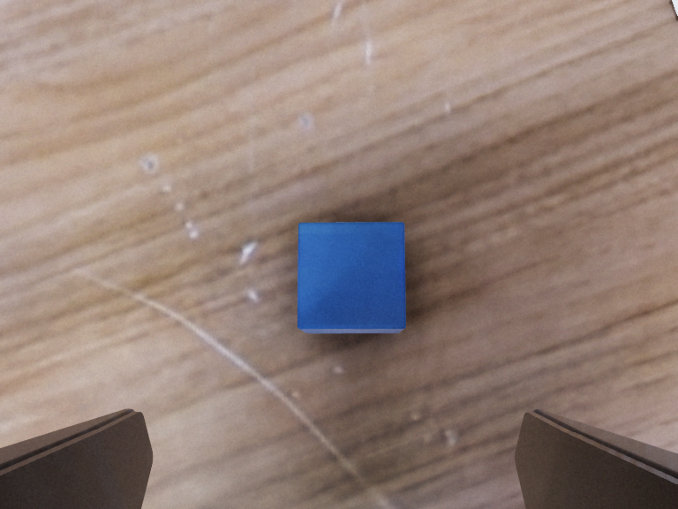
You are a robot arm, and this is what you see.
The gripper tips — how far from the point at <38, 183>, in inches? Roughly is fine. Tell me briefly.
About 5 inches.
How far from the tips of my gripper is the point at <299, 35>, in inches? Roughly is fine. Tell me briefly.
About 5 inches.
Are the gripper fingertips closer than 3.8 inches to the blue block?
yes
